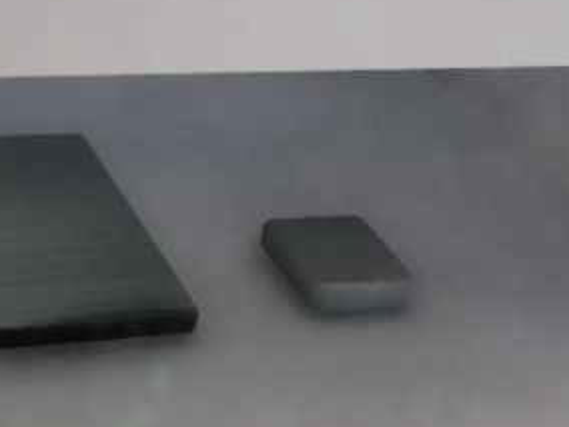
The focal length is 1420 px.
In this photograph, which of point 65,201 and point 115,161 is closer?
point 65,201

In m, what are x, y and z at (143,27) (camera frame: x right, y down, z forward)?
(-0.042, -0.056, 0.422)

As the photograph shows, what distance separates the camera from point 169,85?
0.901 meters

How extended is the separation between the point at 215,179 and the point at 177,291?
6.18 inches

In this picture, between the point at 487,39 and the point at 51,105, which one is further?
the point at 51,105

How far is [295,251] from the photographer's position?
0.691 metres

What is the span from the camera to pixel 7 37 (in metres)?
0.405

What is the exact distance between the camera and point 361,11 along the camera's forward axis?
453 millimetres

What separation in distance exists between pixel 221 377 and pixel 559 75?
0.355m

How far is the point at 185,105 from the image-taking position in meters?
0.876

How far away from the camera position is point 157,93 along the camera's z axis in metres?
0.886

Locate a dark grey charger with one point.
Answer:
[337,257]

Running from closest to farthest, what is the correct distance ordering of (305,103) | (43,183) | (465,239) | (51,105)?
(43,183)
(465,239)
(51,105)
(305,103)

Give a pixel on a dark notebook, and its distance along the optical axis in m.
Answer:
(61, 203), 0.699 m

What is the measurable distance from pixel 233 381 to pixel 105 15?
238mm

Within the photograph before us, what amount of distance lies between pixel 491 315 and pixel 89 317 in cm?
20.8

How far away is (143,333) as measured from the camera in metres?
0.624

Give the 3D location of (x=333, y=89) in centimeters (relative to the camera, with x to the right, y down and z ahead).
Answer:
(3.3, -8.2, 94.1)

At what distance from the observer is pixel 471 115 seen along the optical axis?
0.939m
